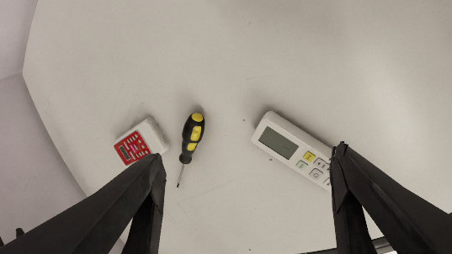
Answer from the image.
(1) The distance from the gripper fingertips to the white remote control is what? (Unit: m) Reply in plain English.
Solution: The Euclidean distance from the gripper fingertips to the white remote control is 0.155m.
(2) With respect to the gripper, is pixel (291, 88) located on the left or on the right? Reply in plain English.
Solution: Pixel (291, 88) lies to the gripper's right.
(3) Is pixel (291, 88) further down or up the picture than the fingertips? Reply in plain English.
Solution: Pixel (291, 88) is further up in the picture.
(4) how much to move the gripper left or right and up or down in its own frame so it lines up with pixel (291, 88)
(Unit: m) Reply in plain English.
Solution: The sideways and vertical offset from the gripper's axis to pixel (291, 88) is 0.048m right and 0.043m down.
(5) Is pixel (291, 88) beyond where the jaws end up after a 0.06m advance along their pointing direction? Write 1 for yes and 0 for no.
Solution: 1
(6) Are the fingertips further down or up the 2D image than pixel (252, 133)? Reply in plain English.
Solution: In the 2D image, the fingertips appear further down.
